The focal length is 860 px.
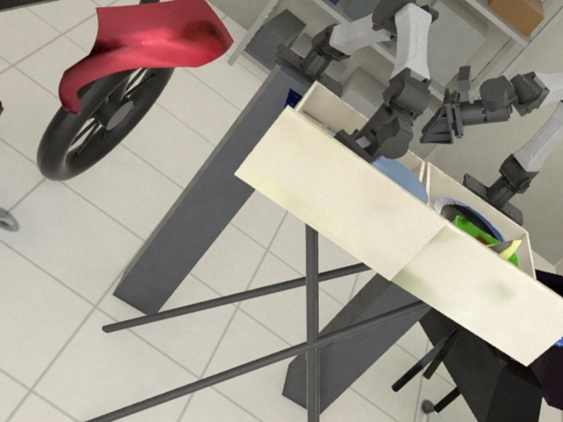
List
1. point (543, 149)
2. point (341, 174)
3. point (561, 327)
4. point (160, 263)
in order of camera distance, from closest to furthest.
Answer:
point (341, 174), point (561, 327), point (543, 149), point (160, 263)

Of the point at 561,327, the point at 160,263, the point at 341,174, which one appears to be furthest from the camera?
the point at 160,263

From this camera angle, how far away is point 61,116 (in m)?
2.462

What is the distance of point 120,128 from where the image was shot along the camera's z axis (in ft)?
9.679

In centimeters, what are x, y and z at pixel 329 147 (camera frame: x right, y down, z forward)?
(8.9, -11.9, 161.1)

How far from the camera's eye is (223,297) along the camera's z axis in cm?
236.3

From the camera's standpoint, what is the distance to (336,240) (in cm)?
171.5

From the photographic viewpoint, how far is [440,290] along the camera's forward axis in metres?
1.738

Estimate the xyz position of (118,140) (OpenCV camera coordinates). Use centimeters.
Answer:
(-55.2, -23.8, 295.7)

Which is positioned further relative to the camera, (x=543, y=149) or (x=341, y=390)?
(x=341, y=390)

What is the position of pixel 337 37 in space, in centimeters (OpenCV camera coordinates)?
(13.3, -41.6, 205.2)

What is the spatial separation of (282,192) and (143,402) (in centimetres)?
78.0

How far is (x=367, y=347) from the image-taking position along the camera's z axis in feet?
8.398

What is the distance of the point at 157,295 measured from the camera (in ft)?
8.462

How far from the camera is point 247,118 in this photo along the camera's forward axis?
87.23 inches

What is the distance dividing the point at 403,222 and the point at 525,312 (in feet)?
1.077

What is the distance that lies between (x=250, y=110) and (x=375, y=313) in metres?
0.712

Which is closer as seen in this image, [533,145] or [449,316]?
[449,316]

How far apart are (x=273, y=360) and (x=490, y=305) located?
23.40 inches

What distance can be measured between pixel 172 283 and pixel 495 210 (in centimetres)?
98.4

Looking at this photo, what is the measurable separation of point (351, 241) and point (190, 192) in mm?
768

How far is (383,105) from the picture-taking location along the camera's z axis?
173.7 cm

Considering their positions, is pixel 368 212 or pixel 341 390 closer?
pixel 368 212
